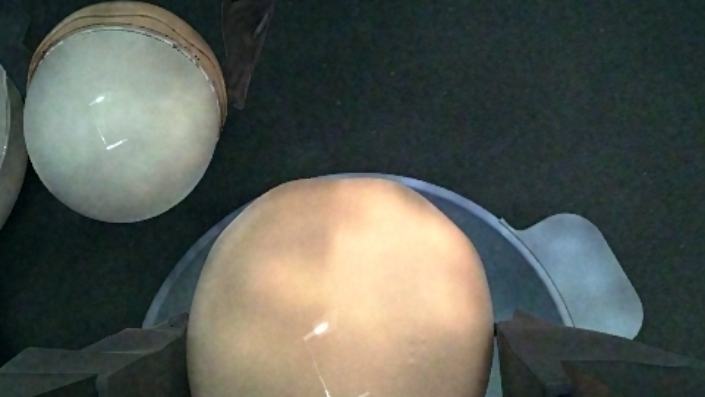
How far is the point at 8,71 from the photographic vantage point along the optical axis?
0.17 meters

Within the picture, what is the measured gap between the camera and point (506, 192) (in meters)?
0.26

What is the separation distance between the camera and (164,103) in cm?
14.5

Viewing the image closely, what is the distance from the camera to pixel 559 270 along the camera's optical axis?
0.644 feet

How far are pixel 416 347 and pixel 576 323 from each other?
0.406 ft

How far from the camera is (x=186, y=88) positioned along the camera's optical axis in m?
0.15

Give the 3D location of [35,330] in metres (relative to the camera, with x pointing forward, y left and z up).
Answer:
(0.255, 0.107, -0.045)

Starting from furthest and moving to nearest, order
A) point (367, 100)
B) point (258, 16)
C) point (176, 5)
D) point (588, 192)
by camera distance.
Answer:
point (176, 5)
point (367, 100)
point (588, 192)
point (258, 16)

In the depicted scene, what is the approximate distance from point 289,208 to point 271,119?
0.19m

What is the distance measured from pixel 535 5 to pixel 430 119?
6.5 centimetres

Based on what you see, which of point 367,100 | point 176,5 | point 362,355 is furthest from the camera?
point 176,5

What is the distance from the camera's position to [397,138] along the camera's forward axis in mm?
272

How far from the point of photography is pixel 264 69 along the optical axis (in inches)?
11.31

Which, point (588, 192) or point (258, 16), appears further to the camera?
point (588, 192)

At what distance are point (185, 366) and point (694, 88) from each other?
0.24 m

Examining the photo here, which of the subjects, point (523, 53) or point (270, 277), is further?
point (523, 53)

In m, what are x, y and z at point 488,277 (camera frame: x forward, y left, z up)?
(0.225, -0.042, -0.024)

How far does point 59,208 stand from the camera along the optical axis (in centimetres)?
27.2

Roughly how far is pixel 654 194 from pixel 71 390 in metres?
0.23

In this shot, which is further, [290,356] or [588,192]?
[588,192]

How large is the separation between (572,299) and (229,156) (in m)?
0.14

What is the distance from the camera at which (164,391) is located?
0.292 ft

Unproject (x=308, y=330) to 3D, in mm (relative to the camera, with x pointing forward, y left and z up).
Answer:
(78, 5, -14)
